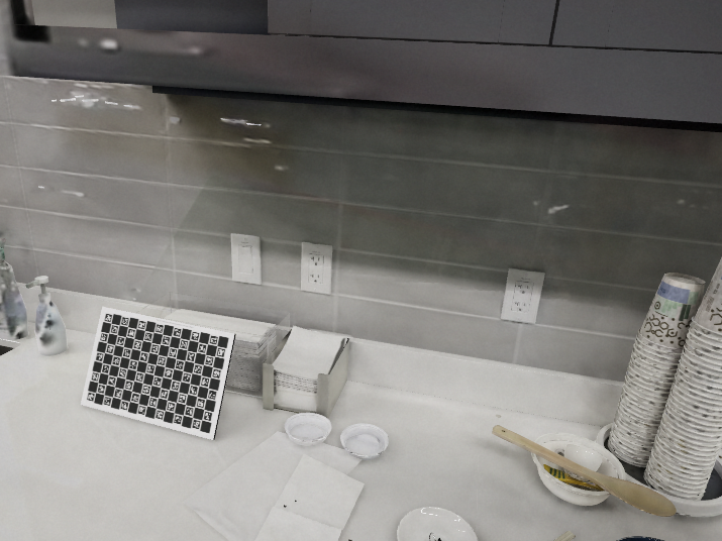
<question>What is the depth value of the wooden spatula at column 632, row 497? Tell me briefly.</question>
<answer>Maybe 801 millimetres.</answer>
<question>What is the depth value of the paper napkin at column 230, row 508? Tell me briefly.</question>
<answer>Maybe 802 millimetres.</answer>
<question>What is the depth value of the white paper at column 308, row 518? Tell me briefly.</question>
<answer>Maybe 788 millimetres.</answer>
